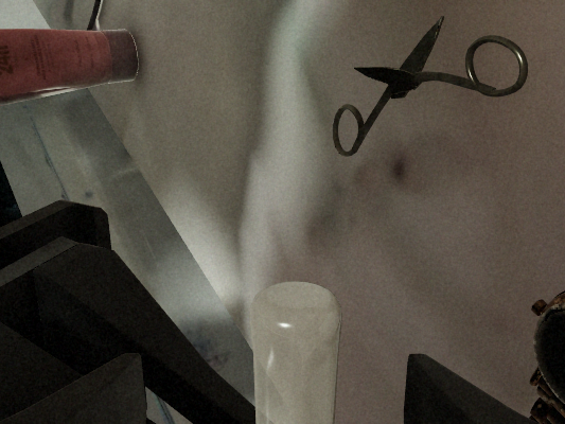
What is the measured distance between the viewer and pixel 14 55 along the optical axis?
0.454m

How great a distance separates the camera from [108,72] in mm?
482

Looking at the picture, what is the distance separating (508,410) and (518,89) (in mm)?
146

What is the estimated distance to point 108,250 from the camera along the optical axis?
0.166 metres

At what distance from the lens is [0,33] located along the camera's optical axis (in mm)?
453

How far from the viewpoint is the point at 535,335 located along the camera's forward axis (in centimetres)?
20.8

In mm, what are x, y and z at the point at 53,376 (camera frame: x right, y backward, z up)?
(-44, -131, -31)

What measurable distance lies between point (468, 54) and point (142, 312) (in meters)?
0.134

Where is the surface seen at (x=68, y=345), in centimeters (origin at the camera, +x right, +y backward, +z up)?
(-4.9, -15.8, -3.1)

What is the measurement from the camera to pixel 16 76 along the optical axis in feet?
1.498

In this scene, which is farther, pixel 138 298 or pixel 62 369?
pixel 138 298

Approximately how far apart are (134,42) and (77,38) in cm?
3.8

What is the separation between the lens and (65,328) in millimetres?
156

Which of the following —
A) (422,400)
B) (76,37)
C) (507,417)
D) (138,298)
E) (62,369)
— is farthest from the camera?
(76,37)

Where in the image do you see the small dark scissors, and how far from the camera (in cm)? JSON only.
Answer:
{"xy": [393, 75], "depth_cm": 25.1}

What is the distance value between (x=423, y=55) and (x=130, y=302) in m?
0.140

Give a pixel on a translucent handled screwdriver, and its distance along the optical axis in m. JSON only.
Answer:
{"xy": [300, 360], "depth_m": 0.108}

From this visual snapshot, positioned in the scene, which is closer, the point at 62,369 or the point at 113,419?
the point at 113,419

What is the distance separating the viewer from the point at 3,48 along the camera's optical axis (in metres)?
0.452
